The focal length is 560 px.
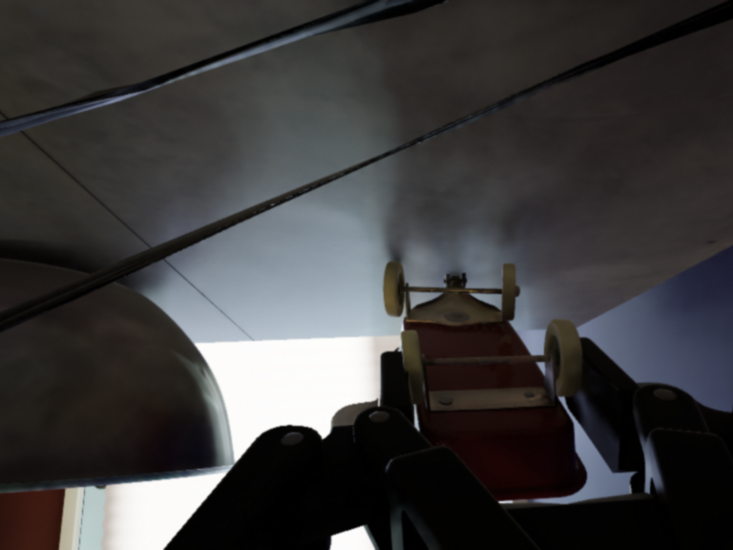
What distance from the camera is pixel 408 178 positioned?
151 mm

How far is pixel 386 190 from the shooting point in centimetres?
15.8

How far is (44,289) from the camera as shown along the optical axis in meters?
0.184

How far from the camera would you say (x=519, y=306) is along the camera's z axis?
12.09 inches

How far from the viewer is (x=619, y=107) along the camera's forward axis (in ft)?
0.394

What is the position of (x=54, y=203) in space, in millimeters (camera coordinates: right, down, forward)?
(-87, -20, 160)

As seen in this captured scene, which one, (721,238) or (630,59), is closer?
(630,59)

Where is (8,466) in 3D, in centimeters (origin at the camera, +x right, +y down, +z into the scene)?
(-9.1, 4.9, 14.6)

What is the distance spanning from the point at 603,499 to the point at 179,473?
129 mm

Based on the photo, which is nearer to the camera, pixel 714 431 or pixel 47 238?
pixel 714 431

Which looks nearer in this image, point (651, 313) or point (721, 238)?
point (721, 238)

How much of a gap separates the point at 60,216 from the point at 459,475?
0.140 meters

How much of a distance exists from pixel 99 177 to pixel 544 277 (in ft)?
0.609

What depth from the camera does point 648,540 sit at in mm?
80

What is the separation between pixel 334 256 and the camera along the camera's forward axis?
0.212m

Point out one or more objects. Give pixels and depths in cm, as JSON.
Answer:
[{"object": "red toy trailer", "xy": [526, 429], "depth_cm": 14.6}]

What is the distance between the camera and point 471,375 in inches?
6.94

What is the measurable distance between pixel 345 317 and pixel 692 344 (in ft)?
0.621
